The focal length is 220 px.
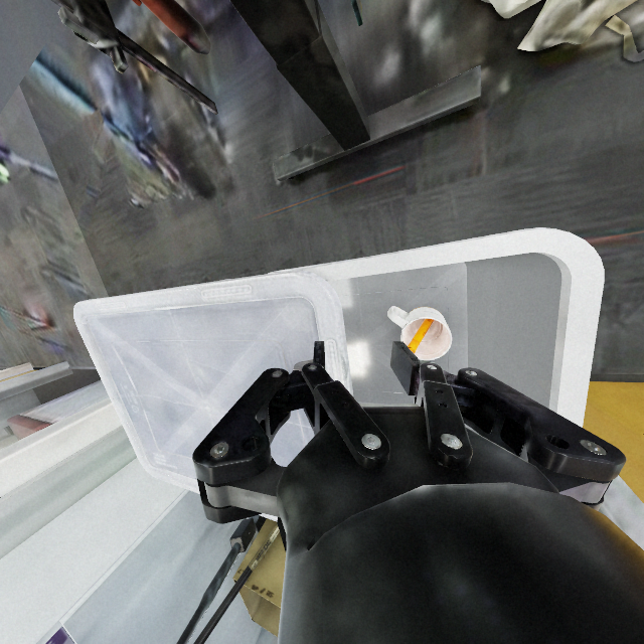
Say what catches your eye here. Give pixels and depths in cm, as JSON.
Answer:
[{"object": "crumpled beige sheet", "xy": [566, 18], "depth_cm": 48.9}]

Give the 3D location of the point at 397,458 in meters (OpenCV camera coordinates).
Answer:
(0.024, 0.044, 0.072)

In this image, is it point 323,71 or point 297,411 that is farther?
point 323,71

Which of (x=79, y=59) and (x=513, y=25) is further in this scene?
(x=79, y=59)

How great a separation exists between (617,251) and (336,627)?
981 millimetres

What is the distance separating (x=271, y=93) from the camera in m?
0.795

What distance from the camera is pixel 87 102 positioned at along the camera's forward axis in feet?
3.712

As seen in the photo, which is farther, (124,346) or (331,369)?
(124,346)

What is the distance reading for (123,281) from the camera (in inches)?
57.39

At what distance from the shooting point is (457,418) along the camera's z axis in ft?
0.267

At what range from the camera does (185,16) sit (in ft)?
0.904

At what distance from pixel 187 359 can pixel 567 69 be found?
106.4cm

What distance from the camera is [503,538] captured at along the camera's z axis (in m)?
0.031

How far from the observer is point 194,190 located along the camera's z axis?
1.040 meters

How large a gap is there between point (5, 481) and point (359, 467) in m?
1.205

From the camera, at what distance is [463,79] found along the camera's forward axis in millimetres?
553

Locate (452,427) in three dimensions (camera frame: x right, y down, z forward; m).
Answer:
(0.045, 0.036, 0.077)

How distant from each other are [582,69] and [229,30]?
1060mm
